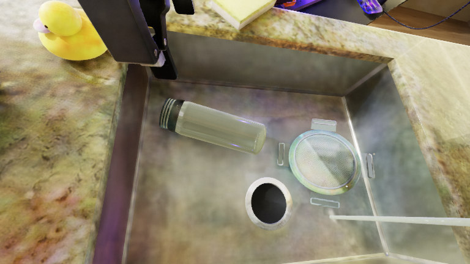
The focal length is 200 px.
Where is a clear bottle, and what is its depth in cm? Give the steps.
Pixel: (224, 126)
Edge pixels: (161, 111), (264, 140)
Size in pixels = √((264 − 161)² + (140 − 111)²) = 107 px
Actual size ≈ 20.3 cm
Distance = focal length × actual size / size in pixels = 200 × 20.3 / 107 = 37.9 cm
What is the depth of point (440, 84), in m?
0.438
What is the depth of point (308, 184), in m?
0.415
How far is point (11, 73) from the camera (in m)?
0.239
